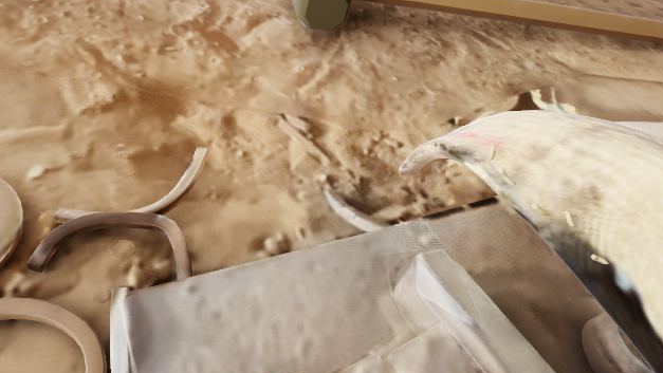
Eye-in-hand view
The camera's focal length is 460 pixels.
From the viewpoint of this photo, the sledgehammer located at x=327, y=4 is 44 centimeters away.
Seen from the camera, pixel x=599, y=325 lies at a depth of 23 centimeters.
Taking depth into account, pixel x=218, y=20 and the sledgehammer located at x=327, y=4 are 12 centimeters apart.
